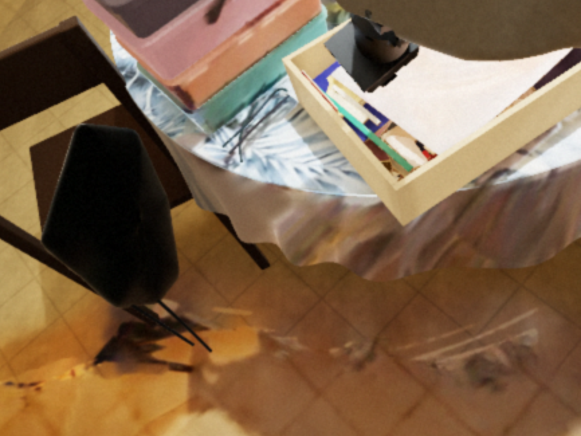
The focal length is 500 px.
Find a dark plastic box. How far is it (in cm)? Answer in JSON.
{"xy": [136, 19], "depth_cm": 59.9}
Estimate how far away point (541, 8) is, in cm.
27.9
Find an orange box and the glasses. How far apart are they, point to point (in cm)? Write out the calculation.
Orange box: pixel (223, 75), depth ≈ 72.7 cm
Glasses: pixel (279, 106), depth ≈ 79.2 cm
Offset in the image plane ≈ 7.6 cm
Depth offset = 79.2 - 72.7 = 6.5 cm
Total distance = √(offset in the image plane² + depth offset²) = √(7.6² + 6.5²) = 10.0 cm
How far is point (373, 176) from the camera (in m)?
0.64
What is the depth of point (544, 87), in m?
0.61
